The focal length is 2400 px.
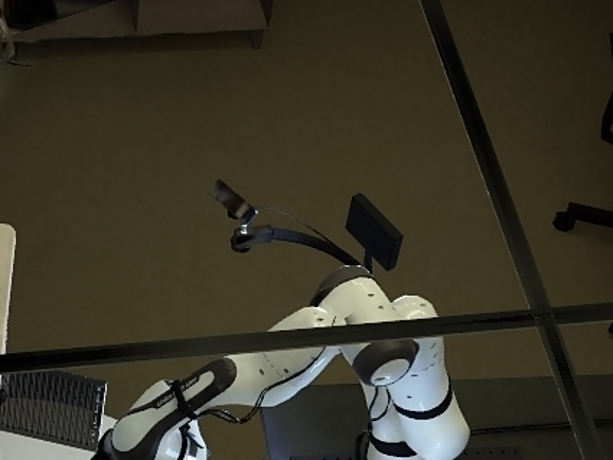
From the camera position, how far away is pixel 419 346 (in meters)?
3.96

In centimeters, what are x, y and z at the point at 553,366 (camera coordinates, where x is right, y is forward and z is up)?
(25.8, 250.5, -14.3)

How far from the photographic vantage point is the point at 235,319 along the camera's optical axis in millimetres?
5995

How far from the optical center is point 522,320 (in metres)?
2.54

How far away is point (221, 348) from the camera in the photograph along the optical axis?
246.1 cm

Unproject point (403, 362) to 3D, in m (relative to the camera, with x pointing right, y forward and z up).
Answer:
(0.158, 3.904, -0.216)

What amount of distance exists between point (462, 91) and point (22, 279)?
11.011 ft

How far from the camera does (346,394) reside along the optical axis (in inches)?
185.78

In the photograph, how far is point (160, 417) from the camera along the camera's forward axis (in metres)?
3.92

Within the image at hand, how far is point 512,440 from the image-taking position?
470.3 centimetres

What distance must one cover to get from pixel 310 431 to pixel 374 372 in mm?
775

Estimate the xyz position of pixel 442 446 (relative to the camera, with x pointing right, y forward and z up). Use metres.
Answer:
(0.236, 4.158, -0.376)

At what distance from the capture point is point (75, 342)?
5875mm

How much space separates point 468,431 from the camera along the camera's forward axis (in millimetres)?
4189

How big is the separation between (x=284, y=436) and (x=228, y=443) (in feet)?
3.67
